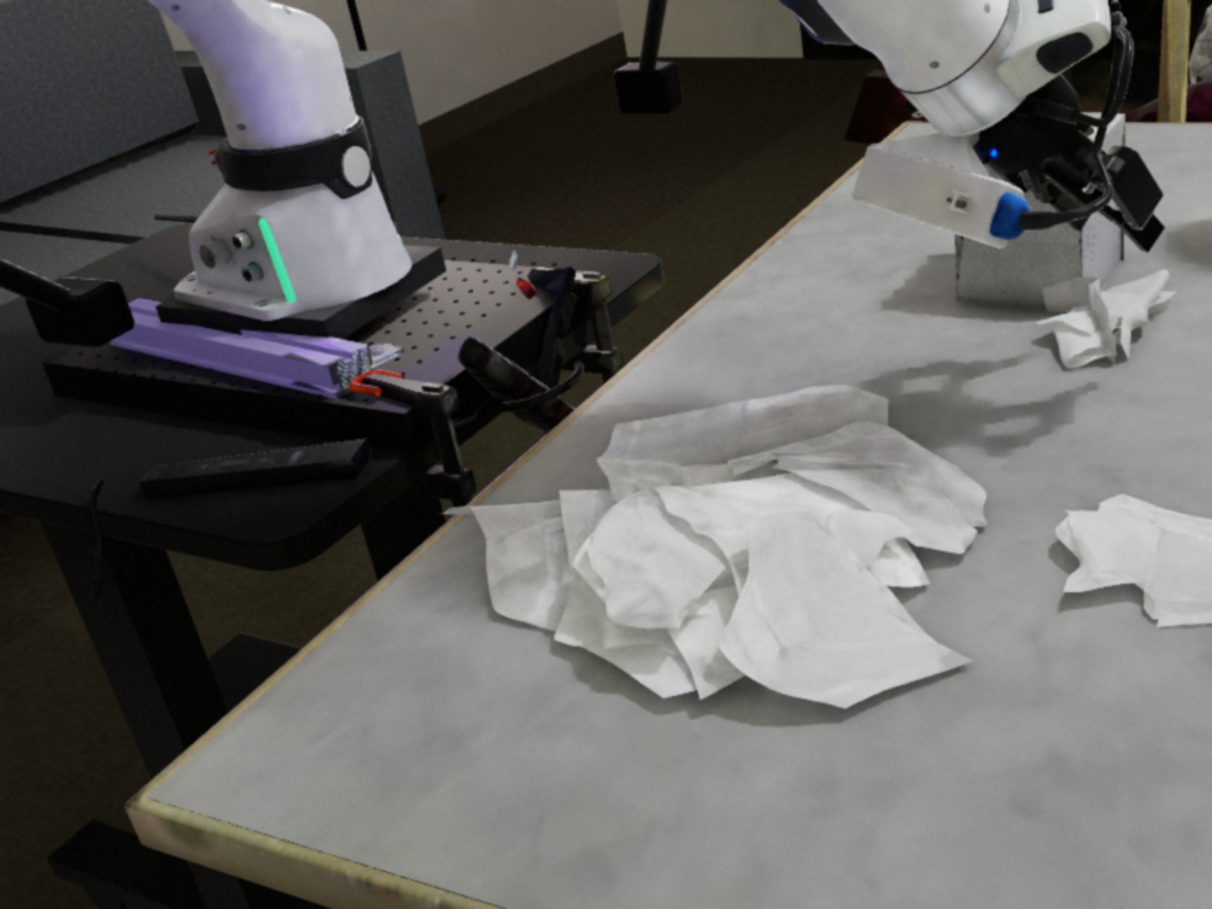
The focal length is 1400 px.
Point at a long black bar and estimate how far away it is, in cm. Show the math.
Location: (337, 453)
Opposite edges: (139, 487), (372, 456)
Size in the image = √((372 - 139)² + (487 - 456)²) = 235 px
Real size ≈ 18.6 cm
Distance = focal length × real size / size in the image = 1400 × 18.6 / 235 = 110.8 cm
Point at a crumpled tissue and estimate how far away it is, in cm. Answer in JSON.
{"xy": [809, 597], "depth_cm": 77.7}
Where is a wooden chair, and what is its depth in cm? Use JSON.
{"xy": [1170, 74], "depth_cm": 185.7}
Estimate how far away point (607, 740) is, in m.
0.74
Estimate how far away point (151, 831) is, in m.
0.75
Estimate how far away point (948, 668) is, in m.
0.75
